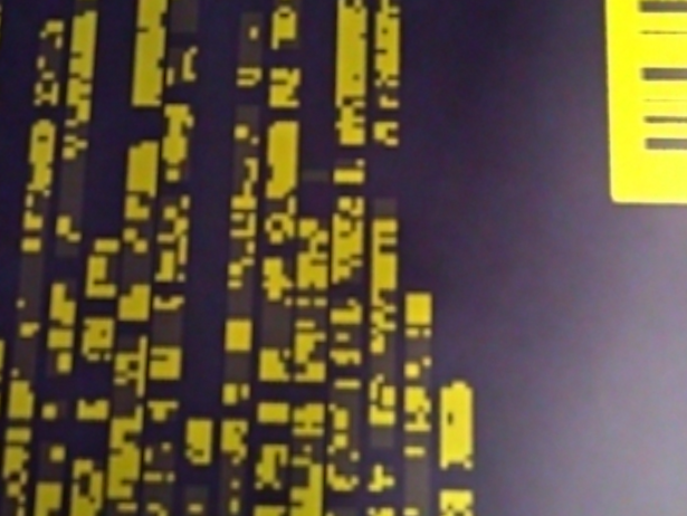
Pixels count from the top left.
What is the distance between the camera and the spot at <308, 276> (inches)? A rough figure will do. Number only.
3

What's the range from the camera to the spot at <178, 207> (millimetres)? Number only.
87

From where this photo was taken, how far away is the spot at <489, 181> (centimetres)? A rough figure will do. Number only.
9

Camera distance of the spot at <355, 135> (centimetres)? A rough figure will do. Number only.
9

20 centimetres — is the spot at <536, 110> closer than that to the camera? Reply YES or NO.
YES

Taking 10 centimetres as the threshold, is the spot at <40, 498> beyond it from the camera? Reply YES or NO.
NO

